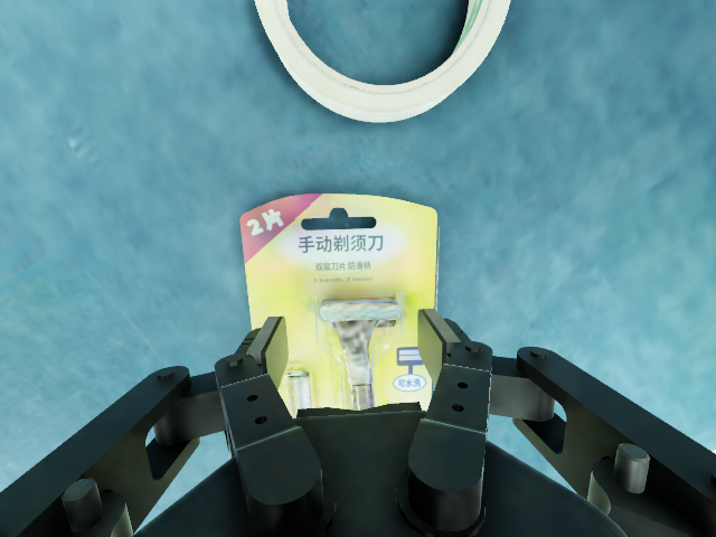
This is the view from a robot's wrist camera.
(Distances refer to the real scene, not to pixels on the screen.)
distance from the spot at [391, 452] to the spot at [546, 143] = 6 inches
the spot at [126, 294] distance from viewpoint = 7 inches
measured depth of the spot at [58, 431] = 7 inches
direct distance the white tape roll at [482, 13]–the spot at [404, 248] = 4 inches
d(the spot at [58, 431], the spot at [246, 208]) = 7 inches
